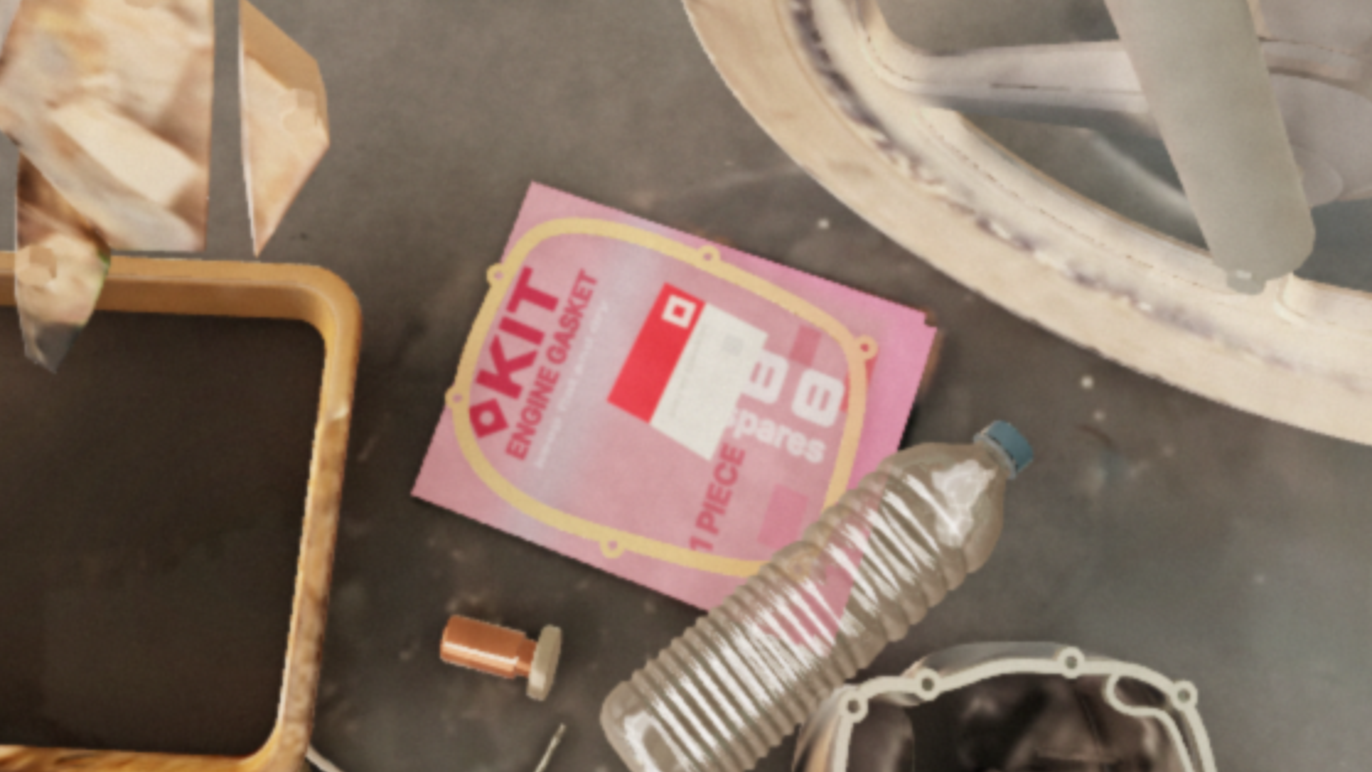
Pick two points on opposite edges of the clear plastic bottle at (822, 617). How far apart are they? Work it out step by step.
True size: about 7.4 cm
Endpoints: (770, 558), (865, 665)
Apparent size = sqrt((865 - 770)^2 + (665 - 558)^2) = 143 px
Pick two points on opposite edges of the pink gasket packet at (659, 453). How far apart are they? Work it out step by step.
True size: about 21.3 cm
Endpoints: (618, 575), (731, 248)
Apparent size = sqrt((731 - 618)^2 + (575 - 248)^2) = 346 px
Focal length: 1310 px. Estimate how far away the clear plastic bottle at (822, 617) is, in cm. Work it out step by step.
Depth = focal length * true size / apparent size = 1310 * 7.4 / 143 = 67.8 cm
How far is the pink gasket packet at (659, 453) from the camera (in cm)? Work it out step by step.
Depth = focal length * true size / apparent size = 1310 * 21.3 / 346 = 80.6 cm
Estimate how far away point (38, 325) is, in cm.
50.4
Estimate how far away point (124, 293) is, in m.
0.759
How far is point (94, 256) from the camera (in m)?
0.472
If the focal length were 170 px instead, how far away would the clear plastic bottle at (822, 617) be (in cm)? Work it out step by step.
Depth = focal length * true size / apparent size = 170 * 7.4 / 143 = 8.8 cm
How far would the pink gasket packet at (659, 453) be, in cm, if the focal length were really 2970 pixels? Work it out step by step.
Depth = focal length * true size / apparent size = 2970 * 21.3 / 346 = 182.8 cm
